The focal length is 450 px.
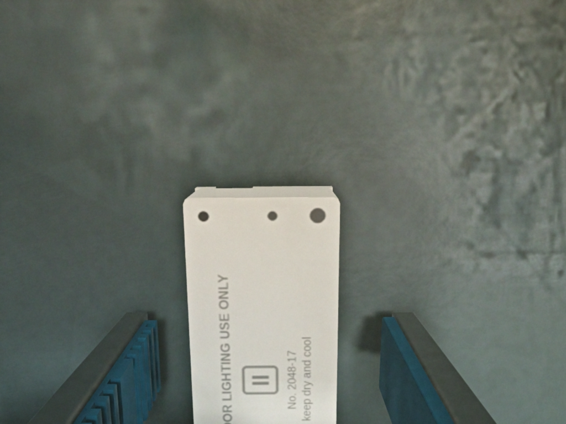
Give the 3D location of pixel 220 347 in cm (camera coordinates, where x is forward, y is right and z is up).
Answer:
(11.4, -1.6, -3.4)

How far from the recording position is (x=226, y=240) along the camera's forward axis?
109mm

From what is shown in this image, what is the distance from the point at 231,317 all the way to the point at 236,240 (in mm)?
20

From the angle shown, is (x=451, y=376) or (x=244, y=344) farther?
(x=244, y=344)

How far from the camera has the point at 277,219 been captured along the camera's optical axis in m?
0.108

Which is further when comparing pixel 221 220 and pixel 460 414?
pixel 221 220

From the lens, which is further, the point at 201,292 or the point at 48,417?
the point at 201,292

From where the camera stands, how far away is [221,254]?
0.360ft

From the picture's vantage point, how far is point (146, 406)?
112mm

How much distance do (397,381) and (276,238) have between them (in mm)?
44

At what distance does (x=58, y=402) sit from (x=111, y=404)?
0.010 m

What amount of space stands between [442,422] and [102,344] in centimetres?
7.4

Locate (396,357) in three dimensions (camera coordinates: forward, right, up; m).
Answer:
(0.106, 0.027, -0.034)

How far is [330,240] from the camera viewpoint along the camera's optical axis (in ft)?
0.358

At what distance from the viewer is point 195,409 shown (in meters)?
0.118

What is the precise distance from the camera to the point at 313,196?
108 millimetres

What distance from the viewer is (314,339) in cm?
11.4
